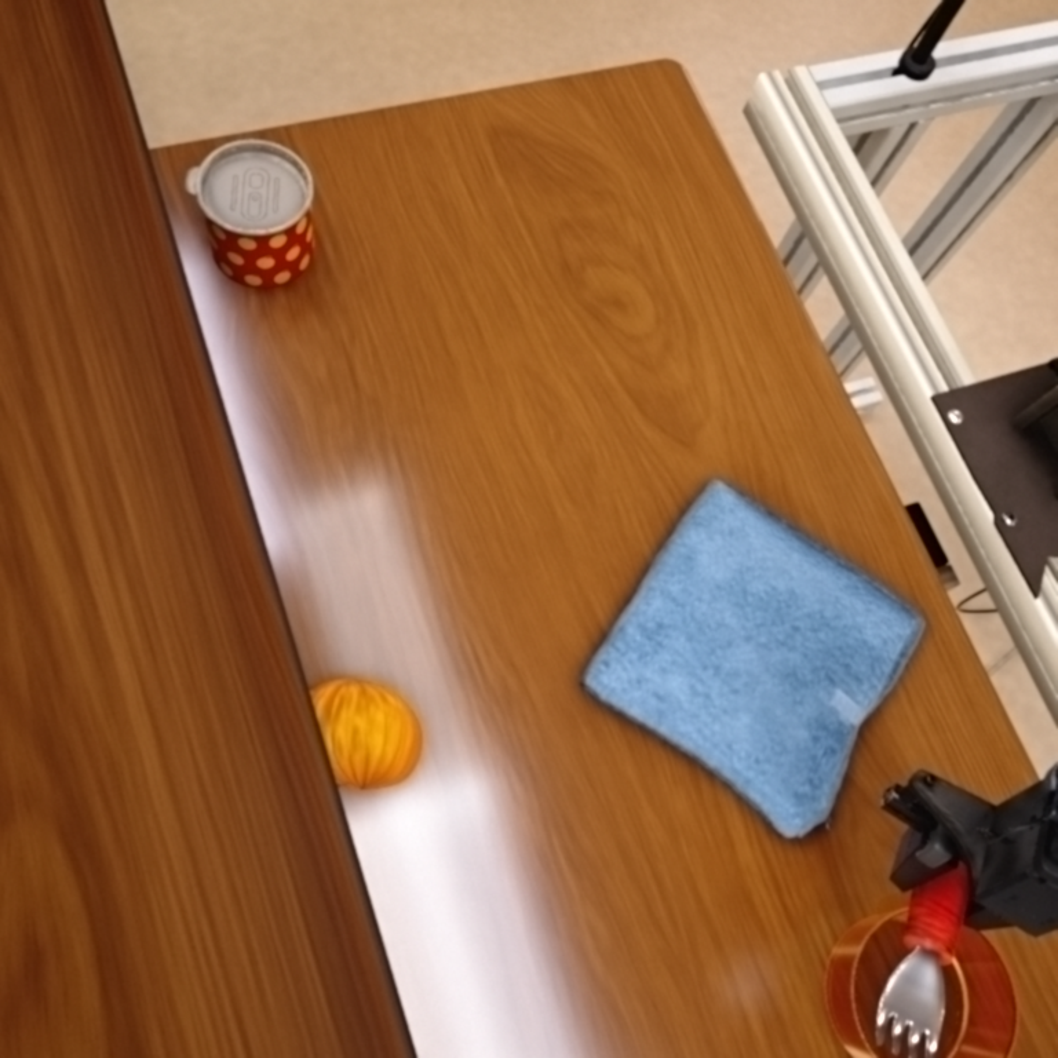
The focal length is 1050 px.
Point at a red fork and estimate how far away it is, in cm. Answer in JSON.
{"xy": [937, 922], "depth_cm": 45.7}
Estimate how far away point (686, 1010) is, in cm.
52.4
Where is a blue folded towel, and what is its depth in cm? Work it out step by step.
Location: (798, 681)
Opposite edges: (640, 585), (859, 726)
Span in the image = sqrt((859 - 640)^2 + (726 - 585)^2) = 260 px
Physical span ≈ 14.2 cm
Depth = focal length * physical span / span in the image = 1050 * 14.2 / 260 = 57.3 cm
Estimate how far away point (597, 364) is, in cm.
64.9
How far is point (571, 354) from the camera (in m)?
0.649
